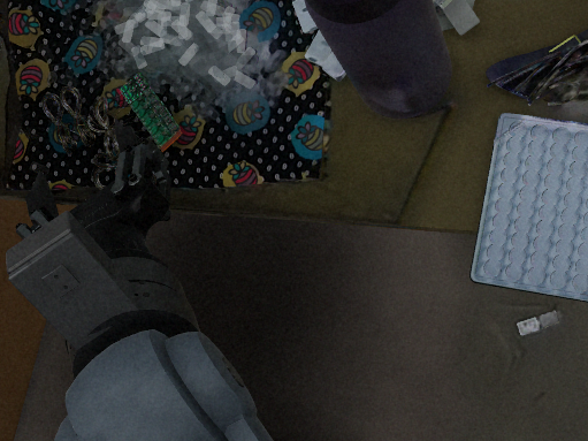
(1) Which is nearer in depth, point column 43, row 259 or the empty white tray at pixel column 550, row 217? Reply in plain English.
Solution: In this photo, of point column 43, row 259 and the empty white tray at pixel column 550, row 217, the one closer to the camera is point column 43, row 259.
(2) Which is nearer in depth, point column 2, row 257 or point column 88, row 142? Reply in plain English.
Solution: In this photo, of point column 2, row 257 and point column 88, row 142, the one closer to the camera is point column 88, row 142.
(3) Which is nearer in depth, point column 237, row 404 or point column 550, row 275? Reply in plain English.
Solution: In this photo, of point column 237, row 404 and point column 550, row 275, the one closer to the camera is point column 237, row 404.
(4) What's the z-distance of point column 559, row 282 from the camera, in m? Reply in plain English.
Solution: Point column 559, row 282 appears at a camera distance of 0.812 meters.
